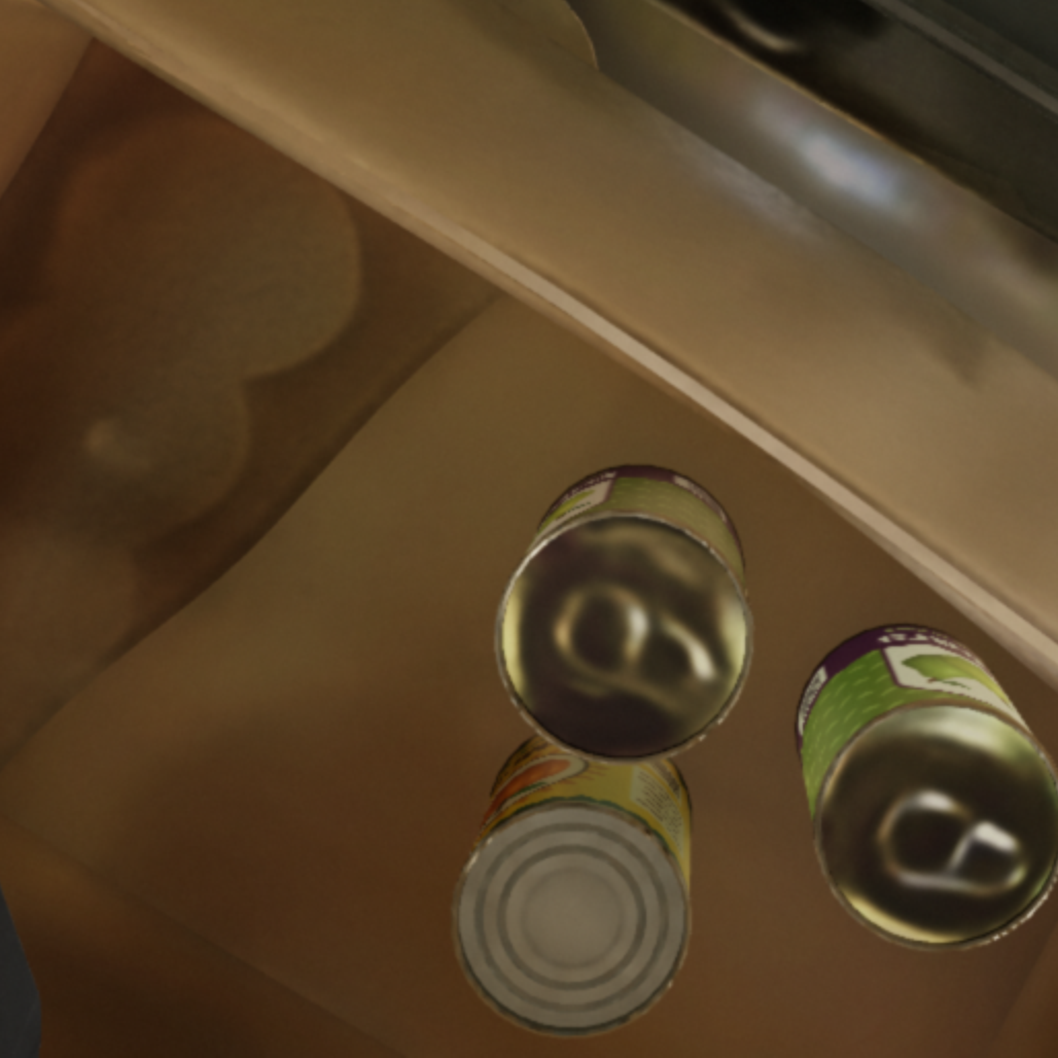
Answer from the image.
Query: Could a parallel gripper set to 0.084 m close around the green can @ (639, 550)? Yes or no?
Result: yes
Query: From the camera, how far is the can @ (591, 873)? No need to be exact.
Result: 0.51 m
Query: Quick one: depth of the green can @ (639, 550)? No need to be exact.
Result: 0.49 m
